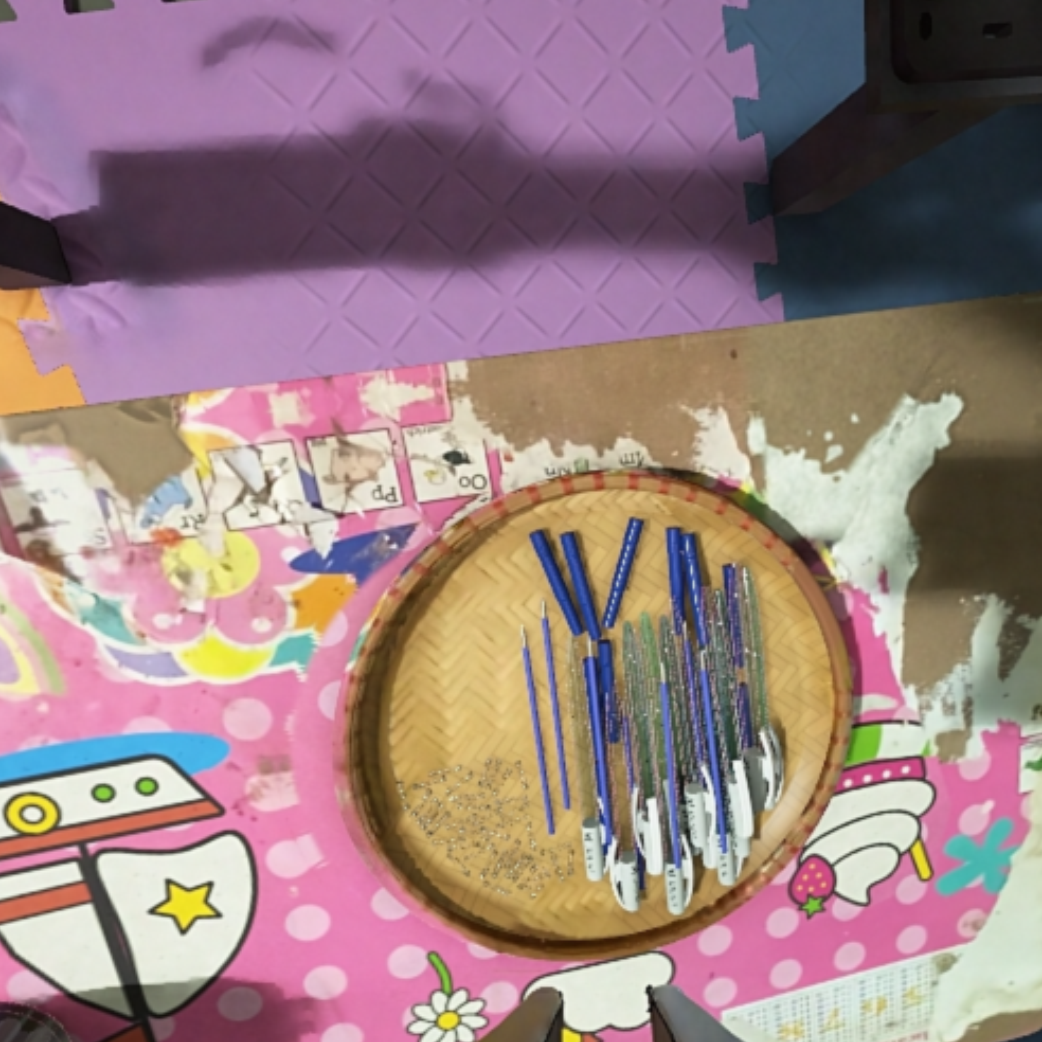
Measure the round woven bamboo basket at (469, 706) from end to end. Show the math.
Actual size ≈ 26.8 cm
Edges: (404, 907), (778, 534)
Size in the image = √((778 − 404)² + (907 − 534)²) = 528 px
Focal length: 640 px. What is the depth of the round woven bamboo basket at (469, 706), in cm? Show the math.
Distance from the camera = focal length × actual size / size in the image = 640 × 26.8 / 528 = 32.5 cm
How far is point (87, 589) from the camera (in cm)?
28.1
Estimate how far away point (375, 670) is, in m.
0.303
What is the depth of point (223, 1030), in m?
0.343
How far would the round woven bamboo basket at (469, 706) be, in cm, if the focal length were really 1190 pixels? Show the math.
Distance from the camera = focal length × actual size / size in the image = 1190 × 26.8 / 528 = 60.4 cm
